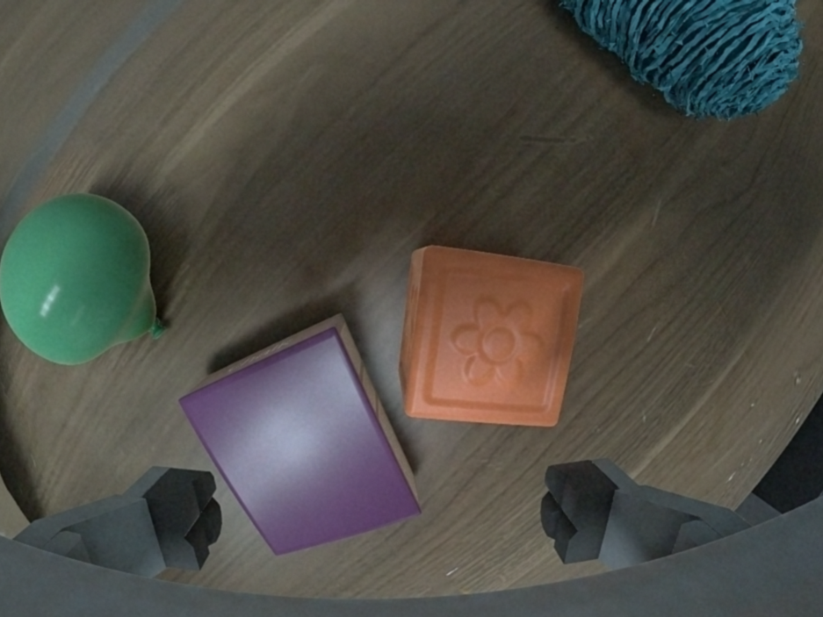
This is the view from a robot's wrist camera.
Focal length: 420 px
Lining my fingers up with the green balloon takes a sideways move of 4.1 inches left.
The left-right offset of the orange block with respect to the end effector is 1.5 inches right.
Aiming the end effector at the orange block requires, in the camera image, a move up.
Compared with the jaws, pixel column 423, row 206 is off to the right.
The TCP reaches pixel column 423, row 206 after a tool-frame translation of 0.7 inches right, 3.0 inches up and 3.8 inches forward.
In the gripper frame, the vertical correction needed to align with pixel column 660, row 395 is 0.5 inches down.
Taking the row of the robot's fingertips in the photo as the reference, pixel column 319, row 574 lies below it.
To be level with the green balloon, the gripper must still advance 1.4 inches.
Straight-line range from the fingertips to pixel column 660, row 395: 7.0 inches.
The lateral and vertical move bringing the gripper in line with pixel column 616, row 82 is 4.6 inches right and 5.9 inches up.
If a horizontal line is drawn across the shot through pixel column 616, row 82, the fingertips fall below it.
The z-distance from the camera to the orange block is 5.2 inches.
